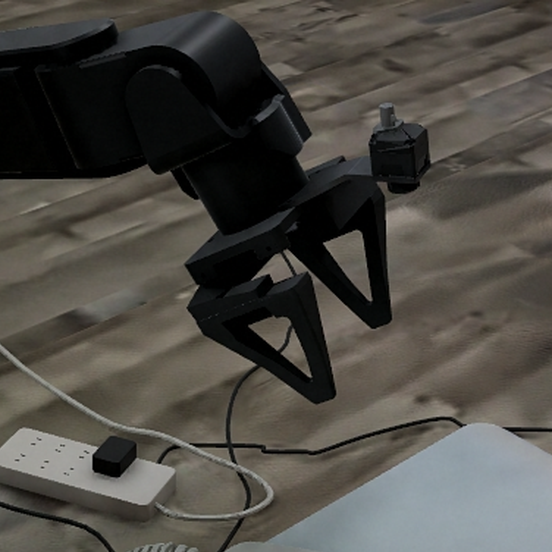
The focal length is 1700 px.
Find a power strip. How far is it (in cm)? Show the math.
Location: (104, 474)
Opposite edges: (4, 444), (172, 491)
Size in pixels = sqrt((172 - 4)**2 + (491 - 444)**2) = 174 px
Real size ~ 23.4 cm
Depth = focal length * real size / size in pixels = 1700 * 23.4 / 174 = 228.6 cm
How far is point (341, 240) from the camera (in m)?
2.872
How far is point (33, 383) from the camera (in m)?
2.411
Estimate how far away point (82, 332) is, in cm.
254.1
